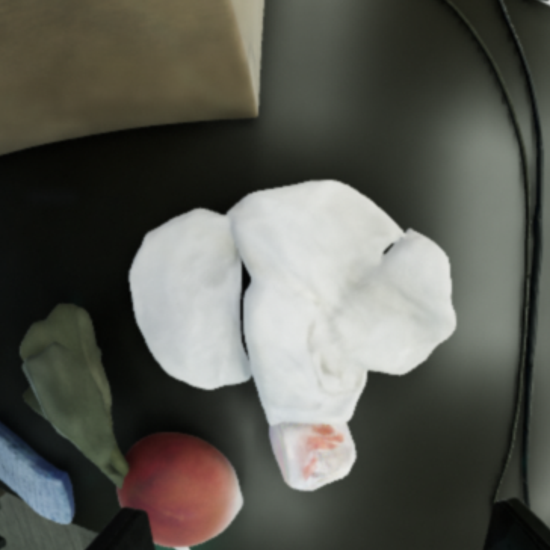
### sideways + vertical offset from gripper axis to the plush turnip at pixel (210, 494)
left by 5.9 cm and down by 5.4 cm

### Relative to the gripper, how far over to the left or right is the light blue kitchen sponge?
left by 24.5 cm

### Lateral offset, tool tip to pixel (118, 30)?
left by 7.8 cm

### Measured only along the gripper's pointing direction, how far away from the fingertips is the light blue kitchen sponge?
13.6 cm

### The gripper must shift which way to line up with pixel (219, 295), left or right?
left

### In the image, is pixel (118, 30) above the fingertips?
yes

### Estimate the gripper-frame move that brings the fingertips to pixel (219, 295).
left by 4.8 cm, up by 6.4 cm and forward by 9.4 cm

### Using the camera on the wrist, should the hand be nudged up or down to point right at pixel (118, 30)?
up

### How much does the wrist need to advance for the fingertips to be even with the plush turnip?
10.0 cm

